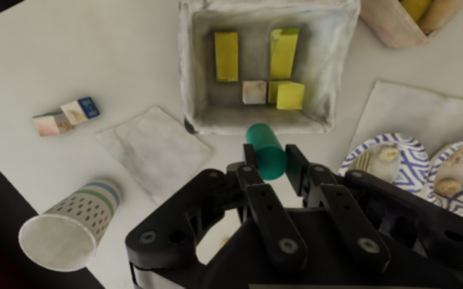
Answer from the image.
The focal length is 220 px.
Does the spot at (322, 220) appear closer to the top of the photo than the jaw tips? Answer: No
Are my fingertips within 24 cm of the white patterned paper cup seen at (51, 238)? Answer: No
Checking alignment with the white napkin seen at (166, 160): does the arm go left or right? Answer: Left
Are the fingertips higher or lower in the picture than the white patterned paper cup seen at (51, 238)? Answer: Higher
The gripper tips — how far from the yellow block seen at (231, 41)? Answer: 18.4 cm
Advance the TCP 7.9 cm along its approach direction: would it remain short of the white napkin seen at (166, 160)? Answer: Yes
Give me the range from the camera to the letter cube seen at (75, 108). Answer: 29.4 cm
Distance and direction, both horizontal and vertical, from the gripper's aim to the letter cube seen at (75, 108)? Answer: Left by 23.5 cm, up by 0.7 cm
